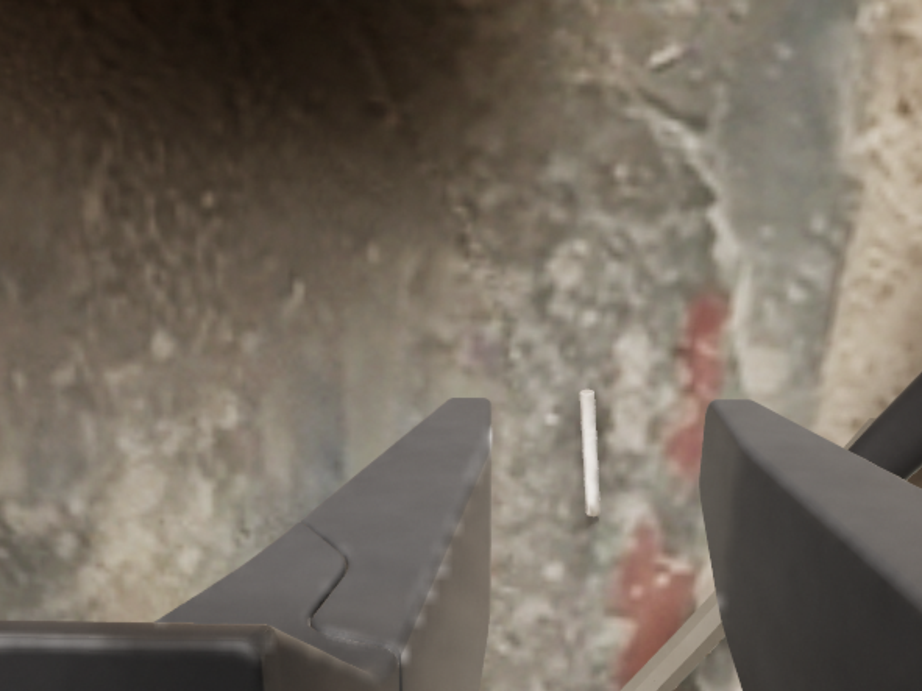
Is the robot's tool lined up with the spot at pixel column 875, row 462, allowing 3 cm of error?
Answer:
No.
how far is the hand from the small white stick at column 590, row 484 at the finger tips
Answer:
Approximately 11.1 cm.
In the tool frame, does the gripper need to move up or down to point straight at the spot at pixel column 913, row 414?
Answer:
Down.
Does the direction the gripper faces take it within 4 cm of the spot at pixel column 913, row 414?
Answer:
No.
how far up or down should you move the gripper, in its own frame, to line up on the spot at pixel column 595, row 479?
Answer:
5.8 cm down.
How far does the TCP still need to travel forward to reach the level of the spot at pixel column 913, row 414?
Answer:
Approximately 8.3 cm.
